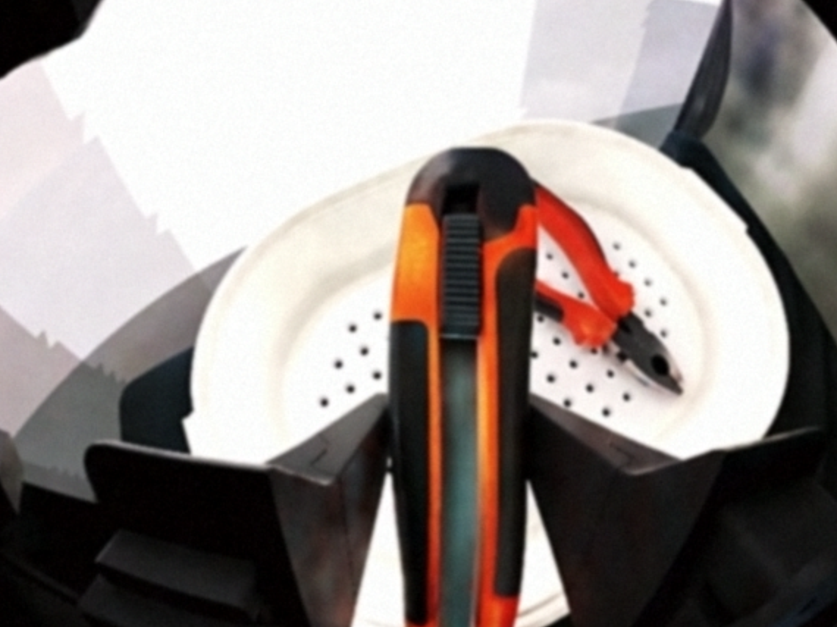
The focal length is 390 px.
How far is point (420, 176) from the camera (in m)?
0.099
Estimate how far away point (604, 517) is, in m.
0.058
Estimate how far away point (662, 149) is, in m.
0.298
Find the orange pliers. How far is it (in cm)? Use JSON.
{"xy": [664, 370], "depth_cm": 18.0}
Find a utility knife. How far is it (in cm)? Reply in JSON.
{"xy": [450, 602], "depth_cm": 8.6}
